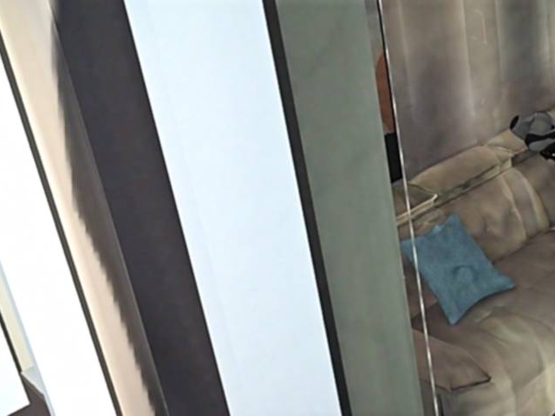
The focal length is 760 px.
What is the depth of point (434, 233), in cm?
335.6
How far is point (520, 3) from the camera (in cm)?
407.2
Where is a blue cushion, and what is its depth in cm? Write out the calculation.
Position in the image: (440, 261)
Opposite edges: (434, 226), (479, 298)
Size in pixels = sqrt((479 - 434)^2 + (298 - 226)^2) = 85 px
Actual size: about 37.9 cm
Depth = focal length * actual size / size in pixels = 760 * 37.9 / 85 = 338.9 cm
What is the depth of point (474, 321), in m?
3.158
